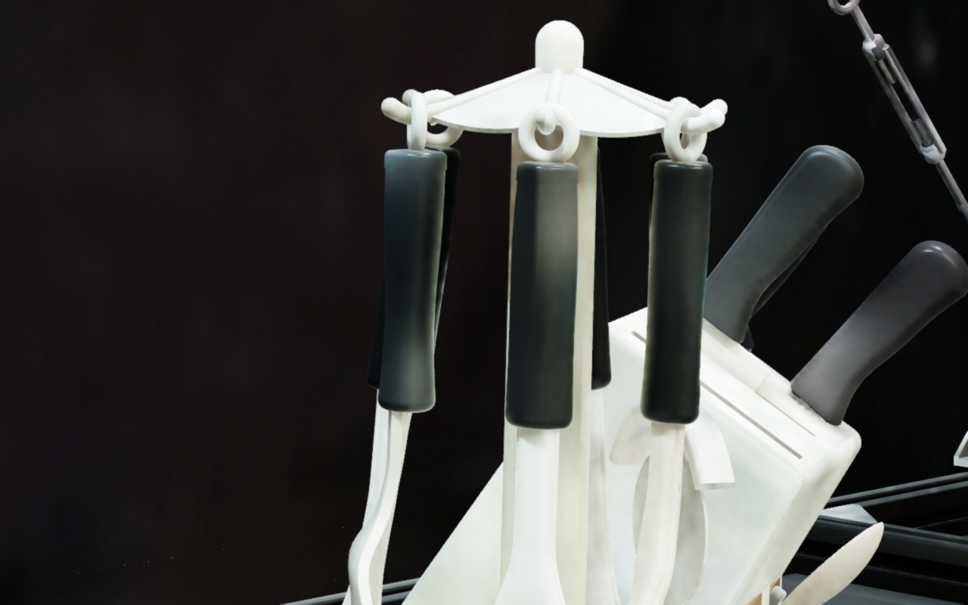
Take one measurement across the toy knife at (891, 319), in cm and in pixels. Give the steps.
Actual size ≈ 5.6 cm
Opposite edges: (809, 406), (957, 252)
Size in pixels = √((957 - 809)² + (406 - 252)²) = 214 px
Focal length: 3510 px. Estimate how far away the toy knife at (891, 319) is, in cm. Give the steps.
Distance = focal length × actual size / size in pixels = 3510 × 5.6 / 214 = 91.9 cm
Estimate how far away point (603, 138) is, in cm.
120.0
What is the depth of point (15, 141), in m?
0.996
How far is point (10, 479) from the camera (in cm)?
100.7
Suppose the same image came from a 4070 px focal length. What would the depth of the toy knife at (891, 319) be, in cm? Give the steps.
Distance = focal length × actual size / size in pixels = 4070 × 5.6 / 214 = 106.5 cm
